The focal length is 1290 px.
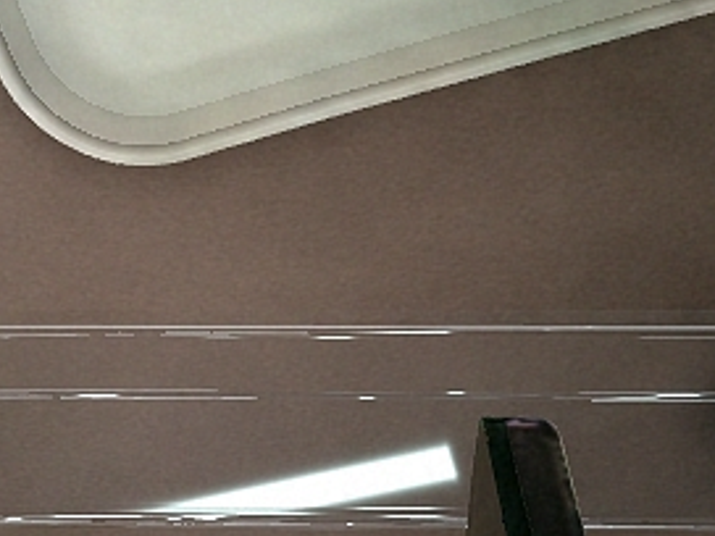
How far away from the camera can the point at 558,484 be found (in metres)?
0.114

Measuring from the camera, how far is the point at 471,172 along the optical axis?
326mm

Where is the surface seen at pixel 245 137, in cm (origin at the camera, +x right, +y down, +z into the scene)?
(-2.6, -3.1, 30.1)

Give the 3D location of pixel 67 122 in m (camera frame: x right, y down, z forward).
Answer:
(-0.069, -0.035, 0.301)

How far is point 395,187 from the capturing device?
1.075 feet

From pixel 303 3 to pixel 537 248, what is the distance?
0.301 feet

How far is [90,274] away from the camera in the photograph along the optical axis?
339mm

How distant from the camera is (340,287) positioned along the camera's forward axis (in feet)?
1.127

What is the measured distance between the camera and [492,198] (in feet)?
1.084

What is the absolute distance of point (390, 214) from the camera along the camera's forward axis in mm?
332

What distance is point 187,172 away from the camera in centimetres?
32.3

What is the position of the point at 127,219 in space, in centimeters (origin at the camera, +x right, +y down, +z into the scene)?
(-6.0, -1.3, 33.0)

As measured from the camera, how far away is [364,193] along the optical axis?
32.8 centimetres
